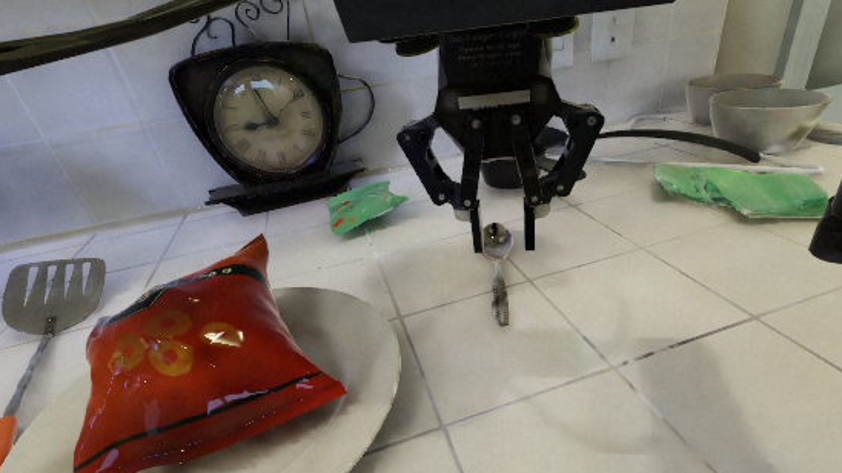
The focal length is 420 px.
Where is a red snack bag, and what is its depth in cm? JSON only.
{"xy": [163, 349], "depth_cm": 20.0}
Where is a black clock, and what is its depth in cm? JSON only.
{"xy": [294, 102], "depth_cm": 51.0}
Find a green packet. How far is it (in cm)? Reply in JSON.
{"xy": [718, 181], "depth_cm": 44.8}
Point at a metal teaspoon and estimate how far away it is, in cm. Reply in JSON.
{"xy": [493, 249], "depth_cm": 40.0}
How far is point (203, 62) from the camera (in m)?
0.472
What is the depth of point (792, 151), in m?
0.540
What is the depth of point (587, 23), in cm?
64.2
